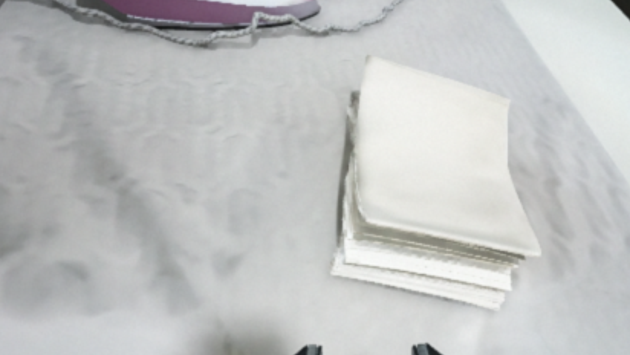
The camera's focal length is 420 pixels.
Input: depth from camera for the point at 68,28
1. 407 mm
2. 2725 mm
3. 1446 mm
4. 767 mm
Output: 1
Input: Quick one: depth of the point at 344,32?
1. 220 mm
2. 474 mm
Output: 2
Input: distance from camera to the point at 402,107?
1. 1944 mm
2. 321 mm
3. 585 mm
4. 1066 mm
Output: 2
